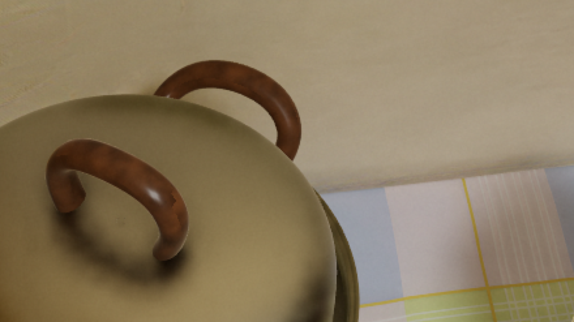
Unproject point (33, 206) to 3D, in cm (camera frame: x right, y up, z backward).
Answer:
(-14.3, -2.6, -77.1)

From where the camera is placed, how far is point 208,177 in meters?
0.792

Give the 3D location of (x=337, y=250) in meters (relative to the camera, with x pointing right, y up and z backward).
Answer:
(0.032, -0.057, -0.850)

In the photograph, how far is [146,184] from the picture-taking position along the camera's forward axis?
718 mm

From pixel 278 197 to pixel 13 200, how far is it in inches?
5.92

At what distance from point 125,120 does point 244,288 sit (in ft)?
0.467

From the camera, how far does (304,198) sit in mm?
800

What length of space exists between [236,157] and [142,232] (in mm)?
81

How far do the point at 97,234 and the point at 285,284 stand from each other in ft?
0.355

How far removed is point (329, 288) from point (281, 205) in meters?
0.056

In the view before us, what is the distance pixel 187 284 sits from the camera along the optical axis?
74.1 centimetres

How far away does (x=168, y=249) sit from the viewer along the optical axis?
739 mm

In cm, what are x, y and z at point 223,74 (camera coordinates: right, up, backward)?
(-4.3, 5.8, -92.4)

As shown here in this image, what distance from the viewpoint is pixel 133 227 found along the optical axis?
763 mm

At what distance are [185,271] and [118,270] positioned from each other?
0.037m

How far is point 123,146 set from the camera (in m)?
0.805

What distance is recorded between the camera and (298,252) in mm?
769

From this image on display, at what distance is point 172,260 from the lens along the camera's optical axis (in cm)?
75.1

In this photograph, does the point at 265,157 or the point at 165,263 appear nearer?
the point at 165,263
